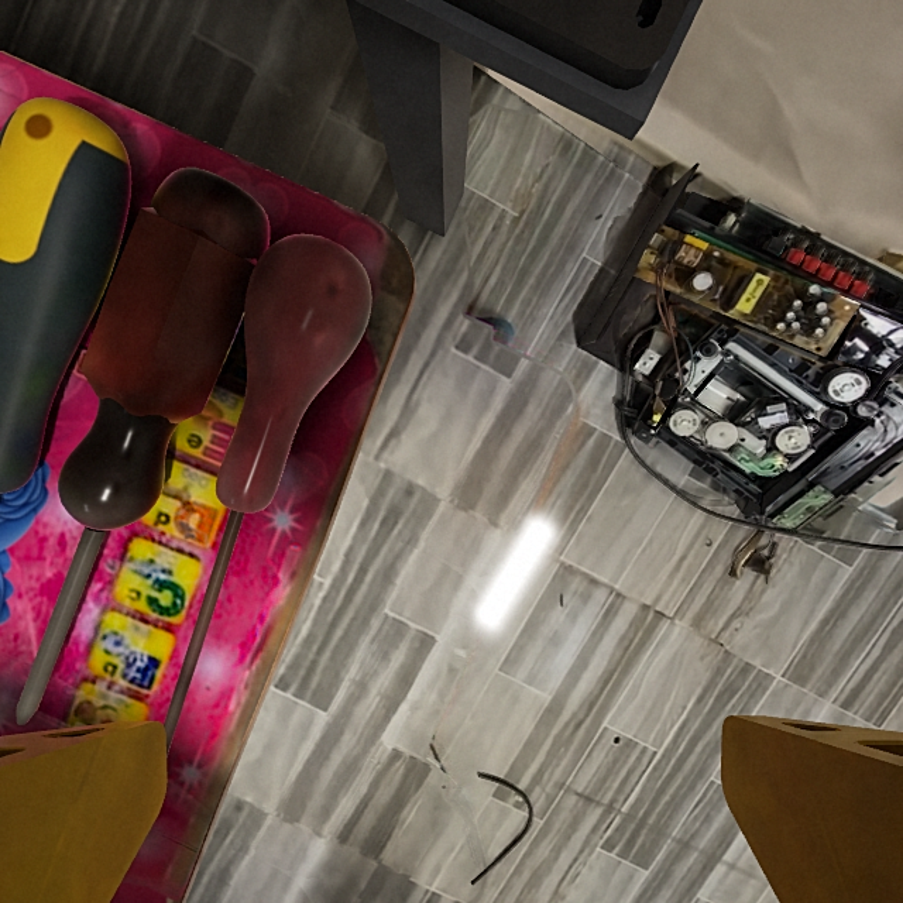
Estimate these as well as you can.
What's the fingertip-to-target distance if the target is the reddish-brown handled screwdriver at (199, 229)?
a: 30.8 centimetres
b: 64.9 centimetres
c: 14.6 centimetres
c
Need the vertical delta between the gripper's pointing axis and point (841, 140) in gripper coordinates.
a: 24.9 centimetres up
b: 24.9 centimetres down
a
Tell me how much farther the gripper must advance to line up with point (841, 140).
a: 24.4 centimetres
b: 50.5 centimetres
a
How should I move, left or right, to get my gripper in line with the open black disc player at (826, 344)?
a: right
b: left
a
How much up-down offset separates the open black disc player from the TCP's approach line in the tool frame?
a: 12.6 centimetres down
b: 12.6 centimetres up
b
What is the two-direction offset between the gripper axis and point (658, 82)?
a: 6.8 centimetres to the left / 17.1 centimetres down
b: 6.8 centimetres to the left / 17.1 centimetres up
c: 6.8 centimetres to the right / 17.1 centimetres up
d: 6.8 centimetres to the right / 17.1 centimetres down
c
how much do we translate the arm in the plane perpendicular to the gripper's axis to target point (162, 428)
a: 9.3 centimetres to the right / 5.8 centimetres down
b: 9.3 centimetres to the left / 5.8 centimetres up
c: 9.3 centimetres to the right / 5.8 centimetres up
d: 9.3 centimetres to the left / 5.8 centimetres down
b
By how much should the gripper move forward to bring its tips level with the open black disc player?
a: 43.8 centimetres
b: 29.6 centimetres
b
